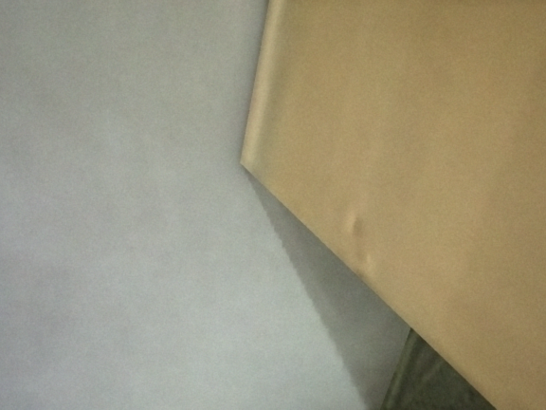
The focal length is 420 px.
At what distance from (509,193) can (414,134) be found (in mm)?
57

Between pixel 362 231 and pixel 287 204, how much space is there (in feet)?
0.298

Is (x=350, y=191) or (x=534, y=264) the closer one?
(x=534, y=264)

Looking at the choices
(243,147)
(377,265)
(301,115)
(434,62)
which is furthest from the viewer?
(243,147)

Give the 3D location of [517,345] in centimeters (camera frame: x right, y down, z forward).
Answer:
(8.8, 5.1, 14.6)

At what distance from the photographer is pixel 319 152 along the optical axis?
0.272 metres

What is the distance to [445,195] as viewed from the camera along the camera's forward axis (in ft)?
0.581

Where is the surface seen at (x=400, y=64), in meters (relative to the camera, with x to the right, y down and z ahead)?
(0.064, -0.070, 0.206)

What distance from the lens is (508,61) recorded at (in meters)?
0.152

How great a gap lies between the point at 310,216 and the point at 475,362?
14.1 cm

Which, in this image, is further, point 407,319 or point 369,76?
point 369,76

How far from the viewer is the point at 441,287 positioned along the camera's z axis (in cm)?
17.8

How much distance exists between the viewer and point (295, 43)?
12.11 inches

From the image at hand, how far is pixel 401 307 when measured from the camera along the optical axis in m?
0.200

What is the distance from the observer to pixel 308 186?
28.3 cm

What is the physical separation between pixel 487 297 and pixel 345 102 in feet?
0.451

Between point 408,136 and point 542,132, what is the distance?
0.066m

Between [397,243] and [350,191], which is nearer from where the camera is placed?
[397,243]

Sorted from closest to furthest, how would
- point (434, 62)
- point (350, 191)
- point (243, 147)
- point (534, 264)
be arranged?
1. point (534, 264)
2. point (434, 62)
3. point (350, 191)
4. point (243, 147)

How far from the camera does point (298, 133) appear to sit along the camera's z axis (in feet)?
0.982

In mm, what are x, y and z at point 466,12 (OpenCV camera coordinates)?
(81, -80, 170)

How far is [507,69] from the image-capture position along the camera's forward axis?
0.152 meters

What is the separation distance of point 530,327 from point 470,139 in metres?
0.074
